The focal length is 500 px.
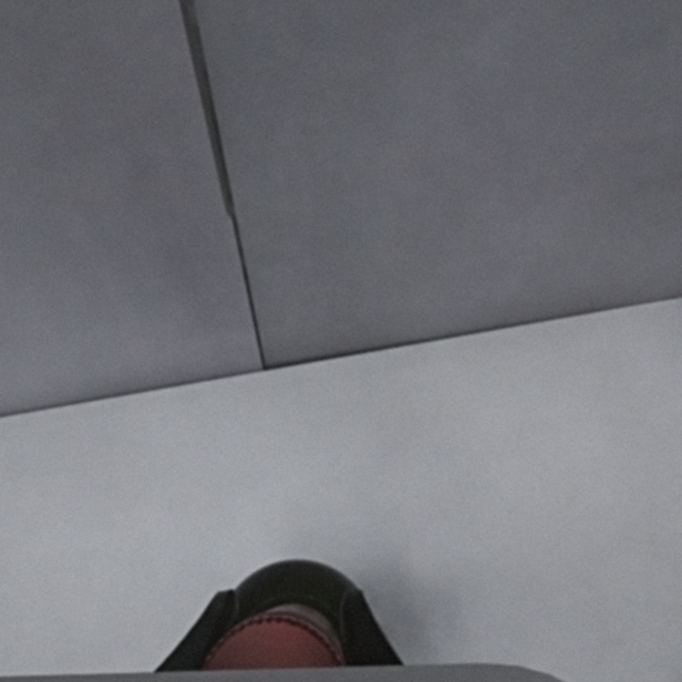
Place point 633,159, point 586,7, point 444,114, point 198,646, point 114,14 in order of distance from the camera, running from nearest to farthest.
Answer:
point 198,646 < point 114,14 < point 586,7 < point 444,114 < point 633,159

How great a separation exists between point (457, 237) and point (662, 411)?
0.24 metres

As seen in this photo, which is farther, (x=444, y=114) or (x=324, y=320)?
(x=324, y=320)

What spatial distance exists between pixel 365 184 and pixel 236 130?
0.238 feet

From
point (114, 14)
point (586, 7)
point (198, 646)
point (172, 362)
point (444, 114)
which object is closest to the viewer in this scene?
point (198, 646)

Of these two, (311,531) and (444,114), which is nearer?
(444,114)

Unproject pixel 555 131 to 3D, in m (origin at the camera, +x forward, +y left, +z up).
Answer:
(0.274, -0.103, 0.098)

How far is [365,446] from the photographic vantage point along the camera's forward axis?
39.2 cm

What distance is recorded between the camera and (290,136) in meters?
0.24

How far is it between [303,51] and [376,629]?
0.658ft

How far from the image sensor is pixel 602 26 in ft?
0.76

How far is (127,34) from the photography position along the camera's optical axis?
18.6 cm

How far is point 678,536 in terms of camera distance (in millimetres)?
368

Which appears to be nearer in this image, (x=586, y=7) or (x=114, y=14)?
(x=114, y=14)

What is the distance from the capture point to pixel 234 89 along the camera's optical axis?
215 millimetres

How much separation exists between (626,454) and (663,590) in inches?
4.04

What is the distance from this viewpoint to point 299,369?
423 millimetres

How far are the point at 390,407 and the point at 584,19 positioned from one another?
0.855 ft

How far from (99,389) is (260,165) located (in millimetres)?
240

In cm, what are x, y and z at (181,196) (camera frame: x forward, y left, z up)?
(24.8, 7.5, 6.4)

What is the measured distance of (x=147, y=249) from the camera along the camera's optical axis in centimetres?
27.3

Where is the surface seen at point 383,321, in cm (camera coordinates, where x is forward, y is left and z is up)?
(40.1, -3.2, 1.0)

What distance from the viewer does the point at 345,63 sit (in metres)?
0.22
